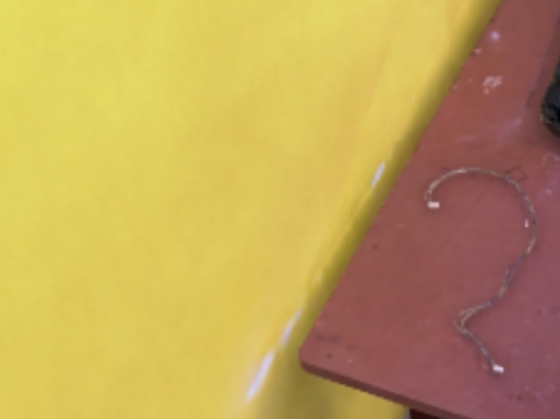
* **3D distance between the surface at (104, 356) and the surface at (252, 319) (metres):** 0.29
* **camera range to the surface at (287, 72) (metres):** 1.57
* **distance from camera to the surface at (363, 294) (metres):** 1.76
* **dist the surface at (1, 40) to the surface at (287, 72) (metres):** 0.48
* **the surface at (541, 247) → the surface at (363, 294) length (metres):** 0.19
